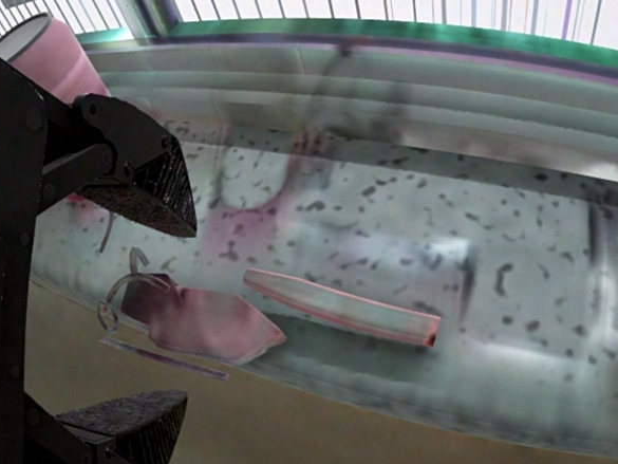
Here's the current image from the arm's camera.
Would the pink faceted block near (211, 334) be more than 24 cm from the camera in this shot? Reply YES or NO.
NO
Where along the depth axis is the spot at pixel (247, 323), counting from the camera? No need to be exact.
Approx. 19 cm
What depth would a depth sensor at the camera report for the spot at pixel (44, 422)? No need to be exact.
Approx. 9 cm
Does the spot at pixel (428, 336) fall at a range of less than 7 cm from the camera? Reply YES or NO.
NO
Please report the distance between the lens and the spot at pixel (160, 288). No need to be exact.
Approx. 20 cm
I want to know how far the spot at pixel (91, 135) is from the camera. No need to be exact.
Approx. 12 cm
